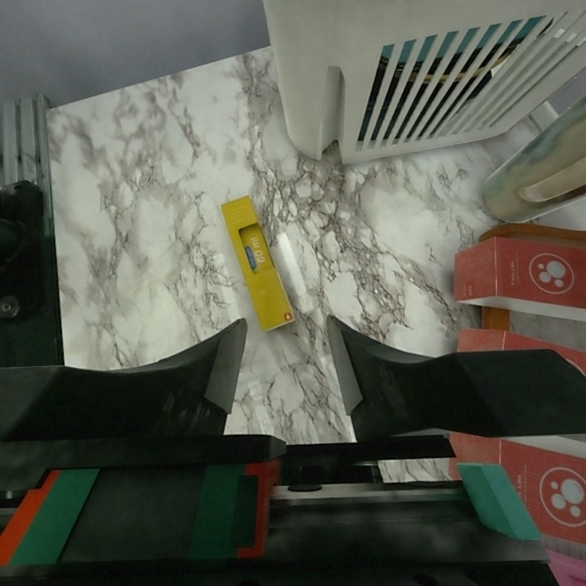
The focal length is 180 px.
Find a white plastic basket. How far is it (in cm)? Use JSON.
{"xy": [351, 33], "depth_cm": 13.4}
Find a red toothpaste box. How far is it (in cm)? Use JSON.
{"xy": [509, 281], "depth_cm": 15.6}
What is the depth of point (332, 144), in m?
0.267
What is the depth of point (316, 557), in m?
0.023
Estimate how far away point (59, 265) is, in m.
0.250
